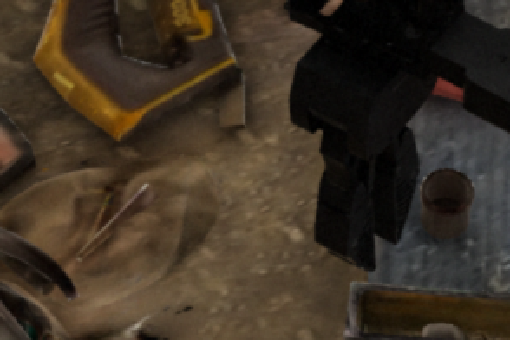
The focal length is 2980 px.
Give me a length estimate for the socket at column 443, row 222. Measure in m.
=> 0.05
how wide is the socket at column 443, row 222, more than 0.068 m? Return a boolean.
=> false
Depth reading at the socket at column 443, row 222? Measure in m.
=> 1.95
